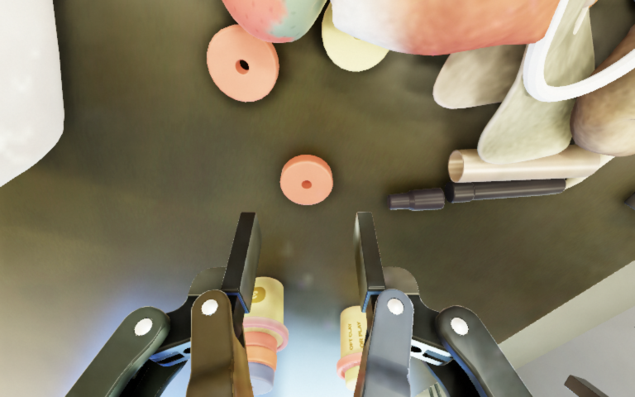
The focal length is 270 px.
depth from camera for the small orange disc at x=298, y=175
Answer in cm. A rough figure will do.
18
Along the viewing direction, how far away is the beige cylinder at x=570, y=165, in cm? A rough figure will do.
17
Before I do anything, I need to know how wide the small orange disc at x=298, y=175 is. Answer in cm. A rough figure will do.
4
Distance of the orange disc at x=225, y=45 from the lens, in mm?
136
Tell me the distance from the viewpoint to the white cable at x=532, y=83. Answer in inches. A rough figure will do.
5
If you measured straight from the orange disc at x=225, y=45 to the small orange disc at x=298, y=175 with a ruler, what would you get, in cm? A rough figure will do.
9
